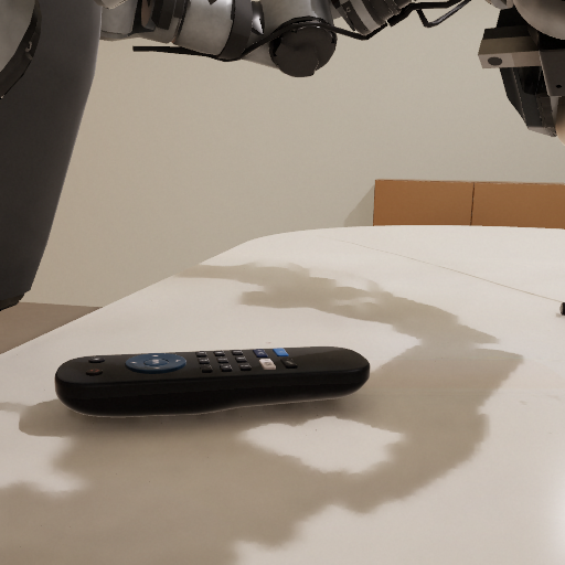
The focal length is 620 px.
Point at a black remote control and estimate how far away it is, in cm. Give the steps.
Position in the image: (152, 387)
Edge pixels: (55, 388), (369, 375)
Apparent size = √((369 − 55)² + (388 − 375)²) = 314 px
Physical size ≈ 13.4 cm
Distance = focal length × physical size ÷ apparent size = 620 × 13.4 ÷ 314 = 26.5 cm
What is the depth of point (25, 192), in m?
0.41
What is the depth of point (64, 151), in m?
0.44
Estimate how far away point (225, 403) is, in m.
0.27
